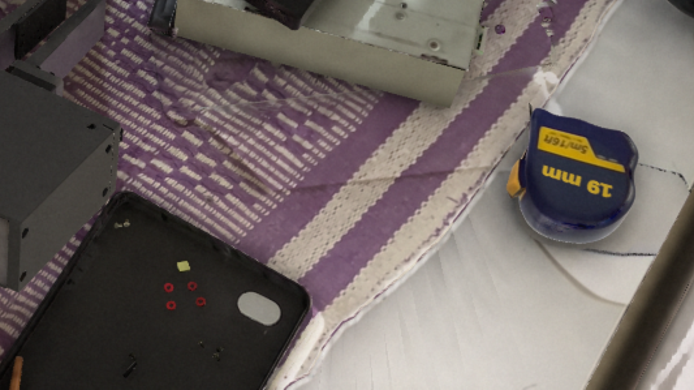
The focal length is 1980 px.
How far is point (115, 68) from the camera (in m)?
1.10
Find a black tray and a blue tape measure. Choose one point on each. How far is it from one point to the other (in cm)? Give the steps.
Black tray: pixel (236, 313), depth ≈ 103.7 cm
Blue tape measure: pixel (577, 180), depth ≈ 106.0 cm
Gap in the image plane ≈ 19.5 cm
Depth gap = 106.0 - 103.7 = 2.3 cm
Straight-line distance = √(gap in the image plane² + depth gap²) = √(19.5² + 2.3²) = 19.6 cm
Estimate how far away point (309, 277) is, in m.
1.05
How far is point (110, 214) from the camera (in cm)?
105.6
